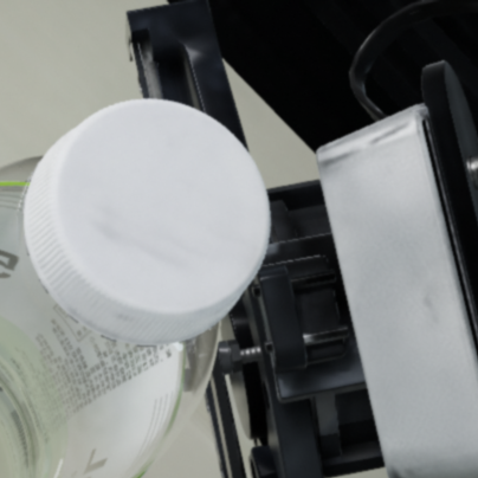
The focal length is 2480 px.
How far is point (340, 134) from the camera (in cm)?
111.6
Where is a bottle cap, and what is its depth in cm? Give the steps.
Pixel: (180, 183)
Endpoints: (61, 307), (234, 135)
Apparent span = √((234 - 61)² + (307 - 135)²) = 244 px
Real span ≈ 4.1 cm
Distance from the camera = focal length × real span / apparent span = 2480 × 4.1 / 244 = 41.7 cm
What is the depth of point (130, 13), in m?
0.556
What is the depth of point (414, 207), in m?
0.462
